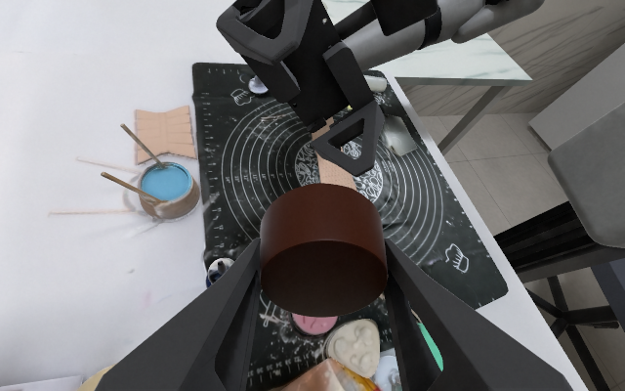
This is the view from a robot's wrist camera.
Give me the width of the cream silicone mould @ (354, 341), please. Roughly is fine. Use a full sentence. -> A grasp on the cream silicone mould @ (354, 341) requires a jaw opening of about 5 centimeters.
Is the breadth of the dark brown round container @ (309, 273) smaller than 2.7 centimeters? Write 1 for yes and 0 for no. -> 0
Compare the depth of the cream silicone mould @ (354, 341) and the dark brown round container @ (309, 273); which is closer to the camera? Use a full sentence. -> Weighing the cream silicone mould @ (354, 341) against the dark brown round container @ (309, 273) for camera distance, the nearer is the dark brown round container.
